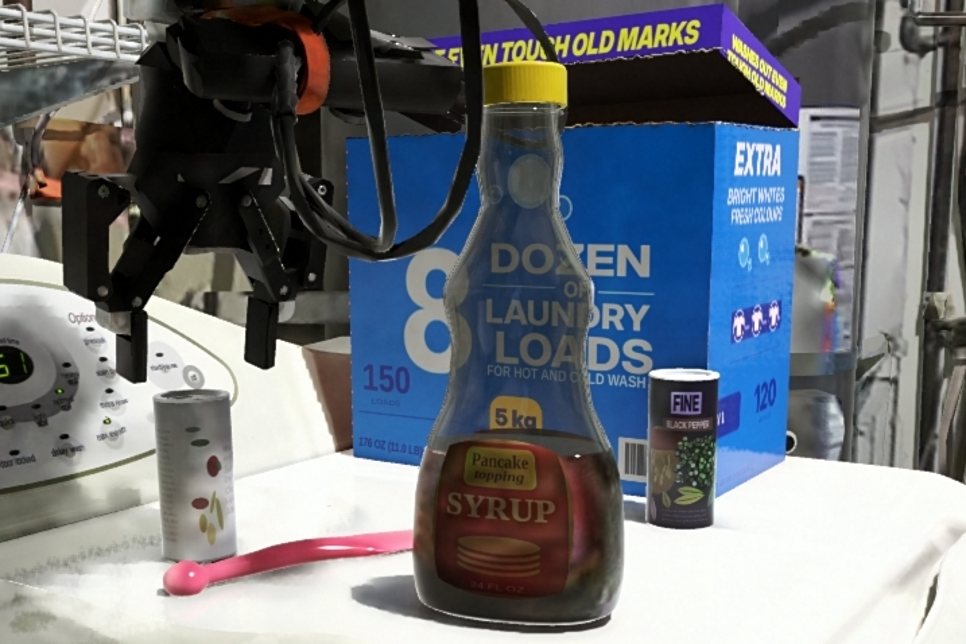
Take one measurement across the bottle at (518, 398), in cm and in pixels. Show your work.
Real span ≈ 22.7 cm
Opposite edges: (518, 102), (518, 623)
Apparent span = 623 - 102 = 521 px
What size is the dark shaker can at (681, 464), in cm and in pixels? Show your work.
Real span ≈ 9.7 cm
Opposite edges: (680, 529), (684, 369)
Apparent span = √((684 - 680)² + (529 - 369)²) = 160 px
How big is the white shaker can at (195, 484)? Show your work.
Real span ≈ 9.6 cm
Opposite edges: (190, 389), (200, 563)
Apparent span = √((200 - 190)² + (563 - 389)²) = 174 px
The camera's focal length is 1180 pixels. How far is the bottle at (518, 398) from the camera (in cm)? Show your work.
Distance = focal length × real span / apparent span = 1180 × 22.7 / 521 = 51.4 cm
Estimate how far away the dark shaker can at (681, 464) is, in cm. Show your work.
Distance = focal length × real span / apparent span = 1180 × 9.7 / 160 = 71.5 cm
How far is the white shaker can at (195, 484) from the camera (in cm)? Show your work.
Distance = focal length × real span / apparent span = 1180 × 9.6 / 174 = 65.1 cm
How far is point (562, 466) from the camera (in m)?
0.512
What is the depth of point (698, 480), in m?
0.689
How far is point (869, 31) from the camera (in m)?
1.751
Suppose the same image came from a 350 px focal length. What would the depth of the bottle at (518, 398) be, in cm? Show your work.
Distance = focal length × real span / apparent span = 350 × 22.7 / 521 = 15.2 cm
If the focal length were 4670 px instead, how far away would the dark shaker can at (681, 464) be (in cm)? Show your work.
Distance = focal length × real span / apparent span = 4670 × 9.7 / 160 = 283.1 cm
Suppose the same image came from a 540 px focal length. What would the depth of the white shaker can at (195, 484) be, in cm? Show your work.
Distance = focal length × real span / apparent span = 540 × 9.6 / 174 = 29.8 cm
